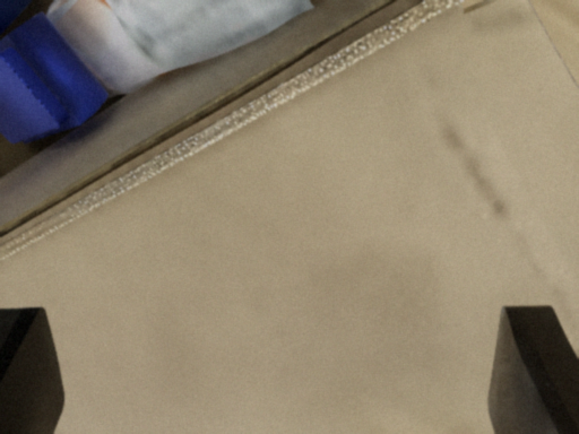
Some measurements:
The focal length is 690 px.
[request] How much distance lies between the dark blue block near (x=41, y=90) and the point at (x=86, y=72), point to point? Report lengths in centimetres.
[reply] 1.9 cm.
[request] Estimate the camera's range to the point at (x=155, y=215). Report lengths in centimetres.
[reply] 14.4 cm.
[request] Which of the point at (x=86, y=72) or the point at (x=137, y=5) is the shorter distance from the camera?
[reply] The point at (x=137, y=5).
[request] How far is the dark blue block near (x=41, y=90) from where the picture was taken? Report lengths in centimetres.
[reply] 20.5 cm.
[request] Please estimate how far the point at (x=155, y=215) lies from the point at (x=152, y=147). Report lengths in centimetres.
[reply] 1.6 cm.
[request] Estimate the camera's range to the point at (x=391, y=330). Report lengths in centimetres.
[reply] 14.8 cm.
